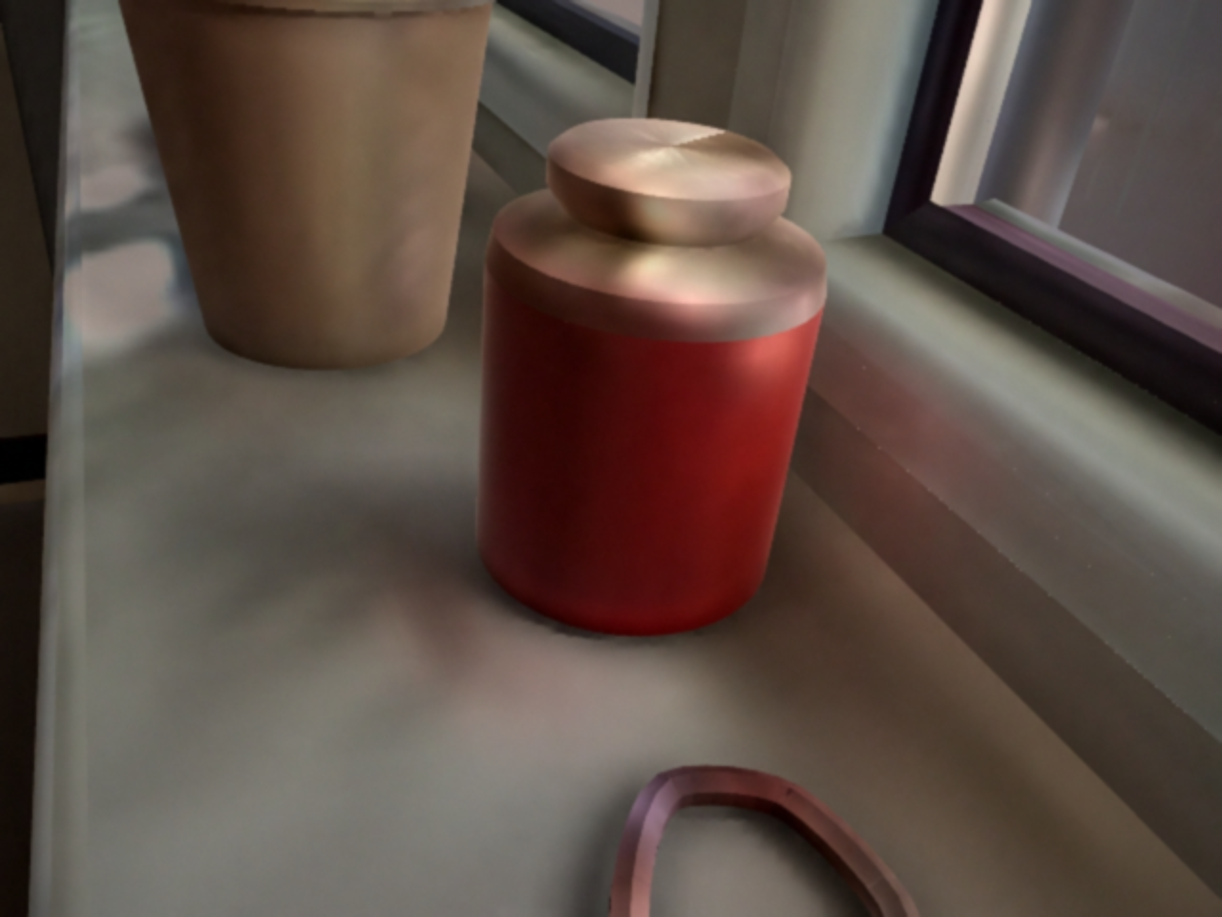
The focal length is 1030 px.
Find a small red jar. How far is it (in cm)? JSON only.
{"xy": [634, 491], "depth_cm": 14.3}
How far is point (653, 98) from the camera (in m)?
0.24
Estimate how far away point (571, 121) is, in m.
0.30
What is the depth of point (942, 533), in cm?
16.9
